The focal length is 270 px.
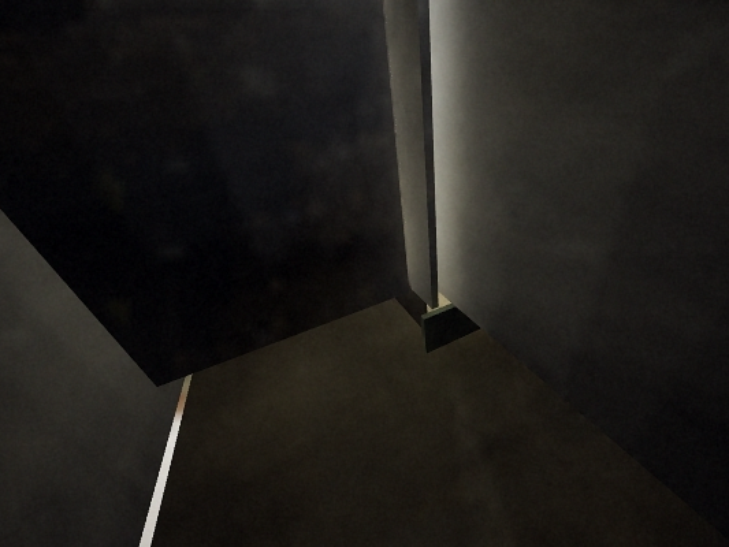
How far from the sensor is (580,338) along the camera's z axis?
1.065 ft

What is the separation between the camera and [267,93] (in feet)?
1.373

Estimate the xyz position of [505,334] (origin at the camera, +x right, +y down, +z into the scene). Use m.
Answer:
(0.255, 0.108, 0.462)

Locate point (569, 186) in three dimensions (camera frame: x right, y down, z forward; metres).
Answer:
(0.228, -0.096, 0.281)

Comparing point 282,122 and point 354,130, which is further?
point 354,130

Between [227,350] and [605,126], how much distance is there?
0.689m

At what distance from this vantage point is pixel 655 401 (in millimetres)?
264

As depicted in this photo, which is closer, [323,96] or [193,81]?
[193,81]

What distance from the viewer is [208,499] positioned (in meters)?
0.461

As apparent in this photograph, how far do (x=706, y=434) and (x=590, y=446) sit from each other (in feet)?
0.766

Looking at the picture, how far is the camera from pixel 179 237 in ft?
1.519

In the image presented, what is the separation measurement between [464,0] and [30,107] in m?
0.557

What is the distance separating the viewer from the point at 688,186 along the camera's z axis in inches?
7.72

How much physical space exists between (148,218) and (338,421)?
48.9 cm

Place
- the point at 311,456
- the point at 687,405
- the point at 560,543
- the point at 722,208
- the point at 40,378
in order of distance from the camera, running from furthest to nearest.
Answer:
the point at 311,456, the point at 40,378, the point at 560,543, the point at 687,405, the point at 722,208

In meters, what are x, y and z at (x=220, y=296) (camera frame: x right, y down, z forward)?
(-0.272, 0.043, 0.529)

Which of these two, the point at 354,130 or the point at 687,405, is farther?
the point at 354,130

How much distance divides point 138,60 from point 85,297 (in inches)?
14.34

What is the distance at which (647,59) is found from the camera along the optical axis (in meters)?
0.197

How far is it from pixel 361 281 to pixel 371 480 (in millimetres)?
375

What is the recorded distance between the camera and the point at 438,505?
39.4cm

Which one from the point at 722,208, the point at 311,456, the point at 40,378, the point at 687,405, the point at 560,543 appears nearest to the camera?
the point at 722,208

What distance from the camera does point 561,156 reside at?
280 millimetres
